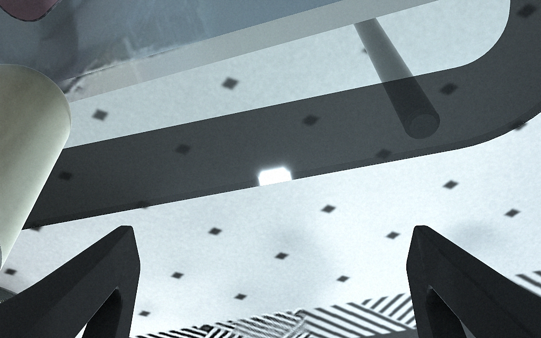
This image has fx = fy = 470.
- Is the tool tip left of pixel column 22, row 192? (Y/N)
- N.
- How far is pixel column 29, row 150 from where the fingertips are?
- 7.2 inches.
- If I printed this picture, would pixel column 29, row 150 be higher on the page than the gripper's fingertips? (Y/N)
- Y.
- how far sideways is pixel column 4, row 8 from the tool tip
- 6.1 inches left.
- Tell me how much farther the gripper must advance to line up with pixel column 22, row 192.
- 4.0 inches.
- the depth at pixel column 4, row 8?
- 10.7 inches.
